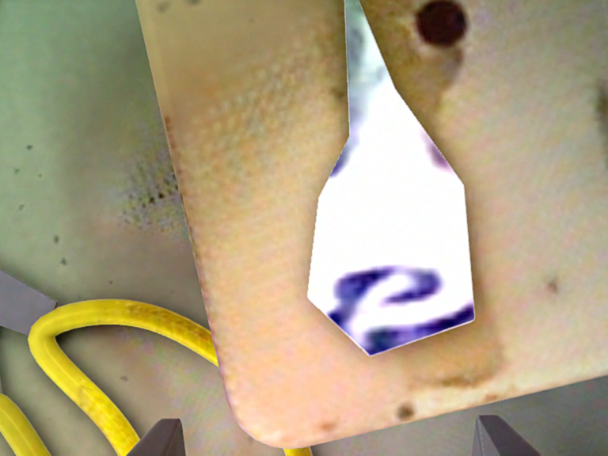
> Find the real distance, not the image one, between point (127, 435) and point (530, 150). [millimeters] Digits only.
168
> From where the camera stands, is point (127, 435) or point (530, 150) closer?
point (530, 150)
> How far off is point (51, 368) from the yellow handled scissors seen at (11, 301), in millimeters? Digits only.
26
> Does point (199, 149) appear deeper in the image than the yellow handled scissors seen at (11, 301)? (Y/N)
N.
